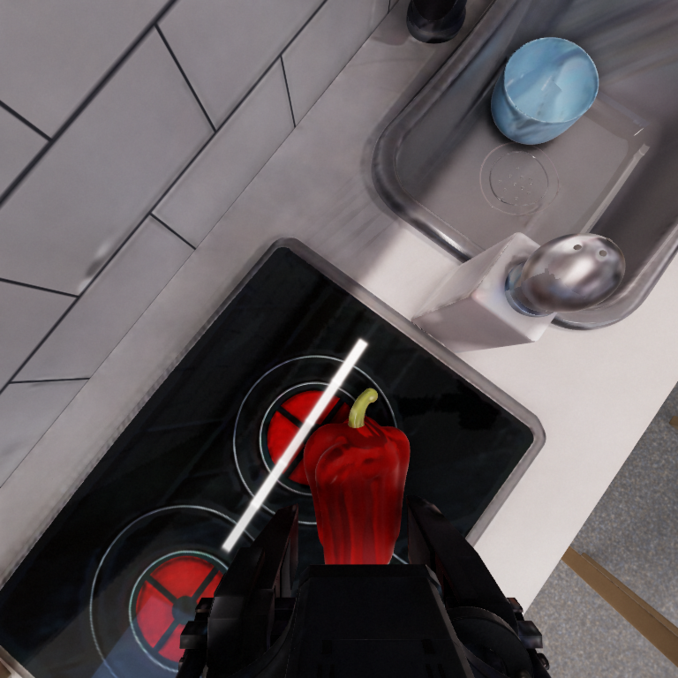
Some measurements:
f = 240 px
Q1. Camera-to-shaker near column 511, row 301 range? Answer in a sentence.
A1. The photo places the shaker near column 511, row 301 at a depth of 86 millimetres.

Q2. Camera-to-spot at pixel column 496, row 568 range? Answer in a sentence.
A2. The photo places the spot at pixel column 496, row 568 at a depth of 140 millimetres.

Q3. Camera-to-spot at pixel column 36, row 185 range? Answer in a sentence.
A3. The photo places the spot at pixel column 36, row 185 at a depth of 82 millimetres.

